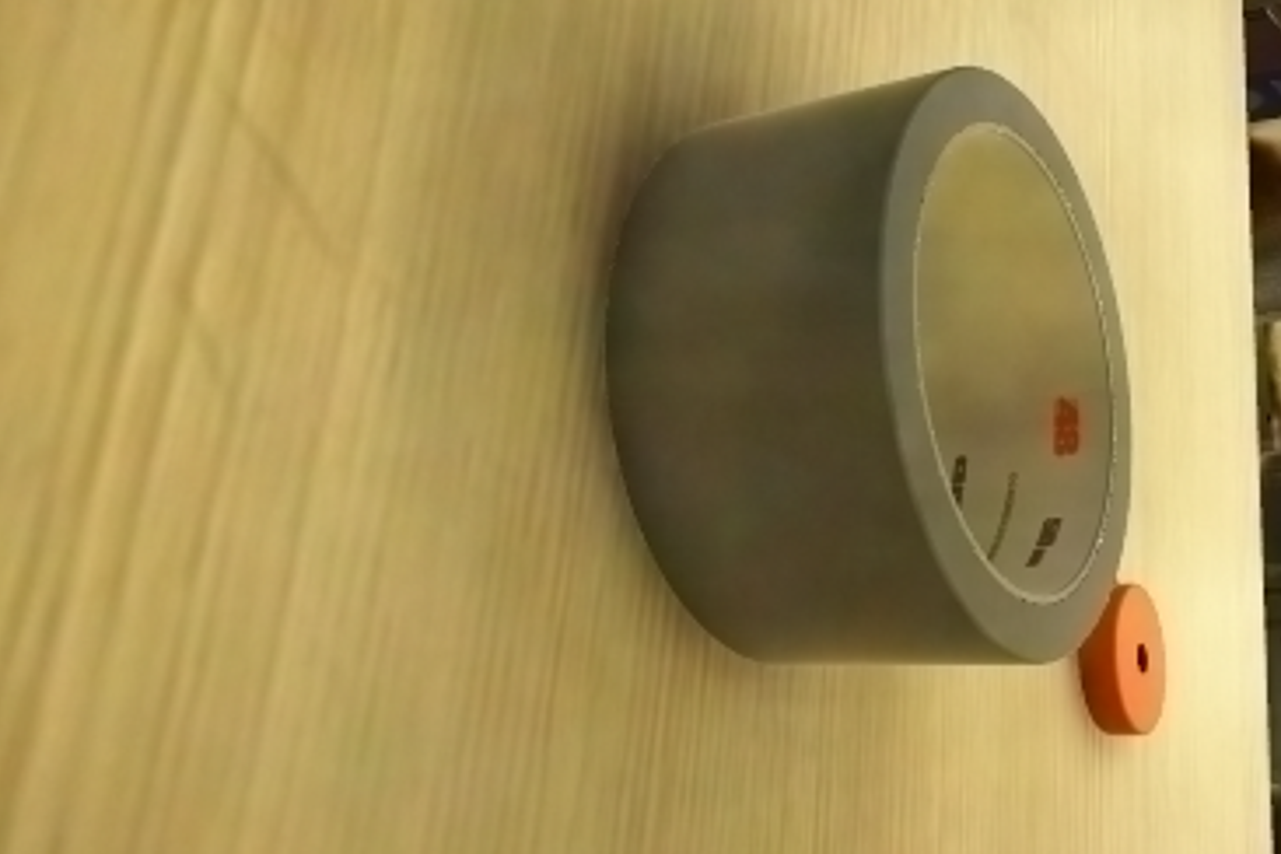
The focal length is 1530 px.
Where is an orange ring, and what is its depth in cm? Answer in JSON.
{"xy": [1135, 708], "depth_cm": 36.8}
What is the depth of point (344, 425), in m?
0.186
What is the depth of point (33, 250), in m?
0.154
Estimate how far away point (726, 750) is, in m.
0.243
